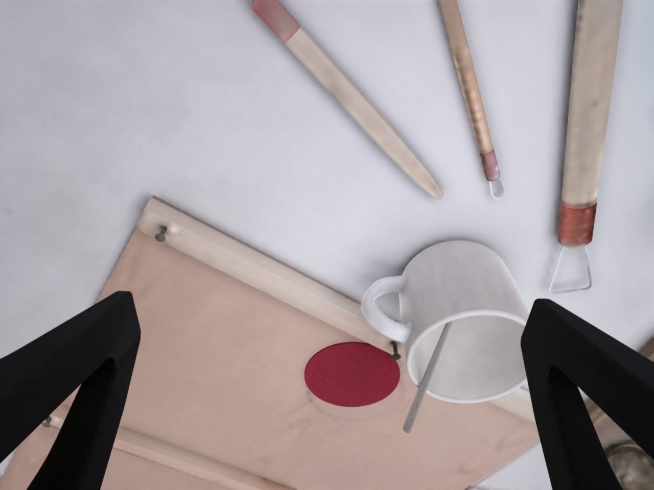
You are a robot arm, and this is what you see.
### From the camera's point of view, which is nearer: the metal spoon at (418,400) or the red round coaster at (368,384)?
the metal spoon

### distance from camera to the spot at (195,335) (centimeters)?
45.5 cm

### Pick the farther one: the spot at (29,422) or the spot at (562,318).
the spot at (562,318)

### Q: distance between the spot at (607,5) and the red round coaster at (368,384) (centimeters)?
35.4 cm

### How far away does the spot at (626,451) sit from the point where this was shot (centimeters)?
48.7 cm

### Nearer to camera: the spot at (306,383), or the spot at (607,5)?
the spot at (607,5)

